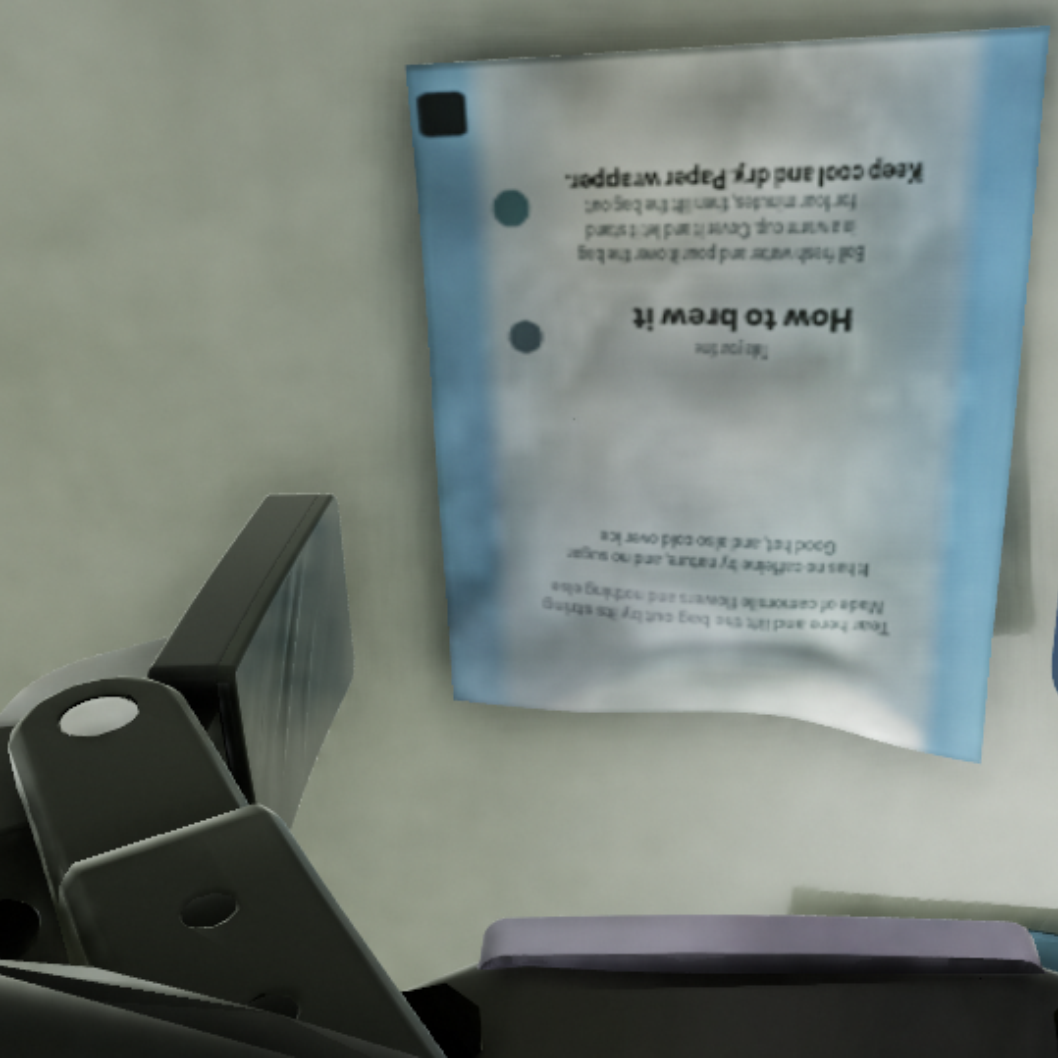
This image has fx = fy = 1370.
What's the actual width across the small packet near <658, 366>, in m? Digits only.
0.066
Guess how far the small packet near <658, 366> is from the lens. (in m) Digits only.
0.152
